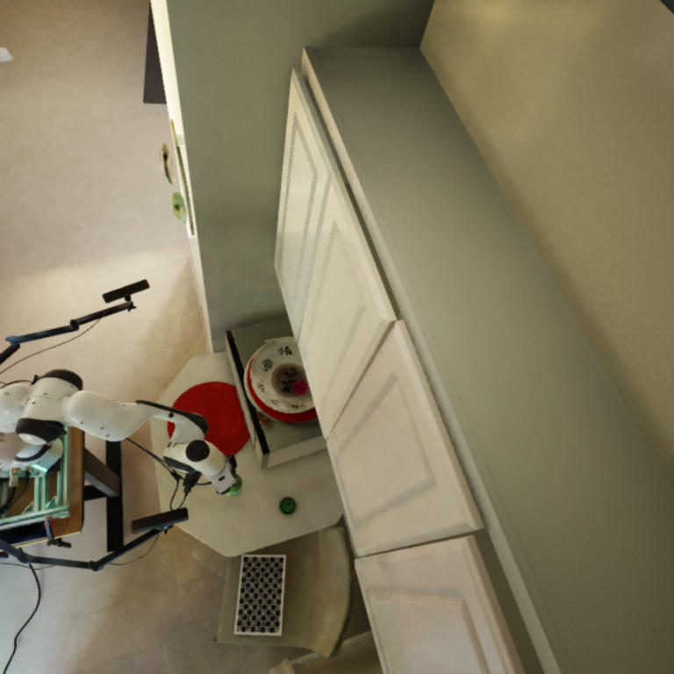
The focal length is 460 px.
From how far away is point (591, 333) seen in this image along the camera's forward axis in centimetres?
77.3

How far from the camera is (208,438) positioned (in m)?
2.02

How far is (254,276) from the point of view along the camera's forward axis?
1.75m

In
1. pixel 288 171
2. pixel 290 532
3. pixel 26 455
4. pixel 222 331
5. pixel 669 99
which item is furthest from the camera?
pixel 222 331

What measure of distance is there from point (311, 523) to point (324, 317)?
1.15 meters

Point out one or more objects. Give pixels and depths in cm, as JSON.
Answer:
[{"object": "checkered board", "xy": [258, 587], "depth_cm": 197.8}, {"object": "cabinet door", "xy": [398, 419], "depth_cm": 80.9}]

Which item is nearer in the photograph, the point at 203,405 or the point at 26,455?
the point at 26,455

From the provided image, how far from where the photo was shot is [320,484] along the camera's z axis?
201.3 centimetres

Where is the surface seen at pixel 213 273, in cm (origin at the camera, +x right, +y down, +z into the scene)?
(-44.6, -23.0, 166.4)

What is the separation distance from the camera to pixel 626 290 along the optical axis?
0.70 m

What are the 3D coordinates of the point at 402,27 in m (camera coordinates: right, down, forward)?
(0.150, -0.709, 1.053)

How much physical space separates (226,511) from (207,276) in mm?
964

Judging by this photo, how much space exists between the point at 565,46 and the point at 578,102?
3.60 inches

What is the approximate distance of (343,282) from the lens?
94.4 cm

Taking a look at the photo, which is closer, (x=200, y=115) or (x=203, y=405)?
(x=200, y=115)

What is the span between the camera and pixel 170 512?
1479mm

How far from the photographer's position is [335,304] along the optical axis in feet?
3.37

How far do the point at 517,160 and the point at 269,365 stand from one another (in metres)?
1.26
